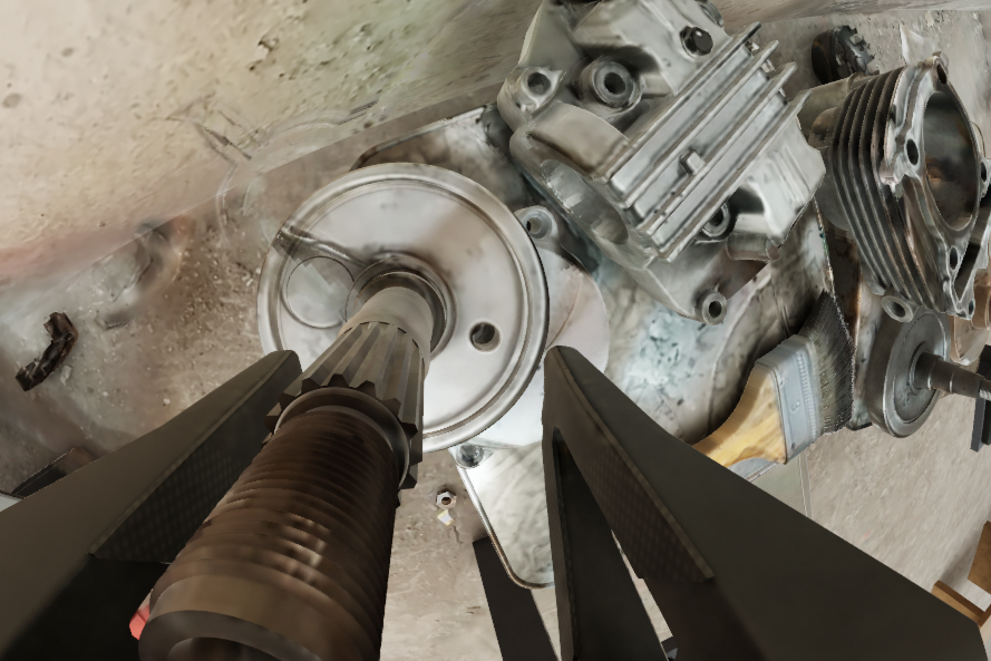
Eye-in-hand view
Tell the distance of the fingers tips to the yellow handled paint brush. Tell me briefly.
Something like 0.23 metres.

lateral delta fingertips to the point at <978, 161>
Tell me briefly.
For the point at <978, 161>: 0.29 metres to the right.

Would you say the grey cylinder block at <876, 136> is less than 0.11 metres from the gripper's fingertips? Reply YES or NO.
NO.

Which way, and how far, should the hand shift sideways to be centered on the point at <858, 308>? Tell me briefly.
About 0.26 metres to the right, I think.

